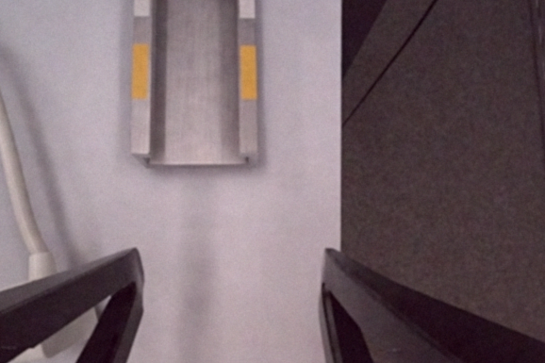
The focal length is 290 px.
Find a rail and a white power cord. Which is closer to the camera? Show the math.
Rail: pixel (197, 20), depth ≈ 17.5 cm
White power cord: pixel (21, 204), depth ≈ 14.3 cm
Comparison: 14.3 < 17.5
Answer: white power cord
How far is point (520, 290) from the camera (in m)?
0.794
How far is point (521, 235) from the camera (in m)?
0.812
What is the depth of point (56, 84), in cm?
17.6
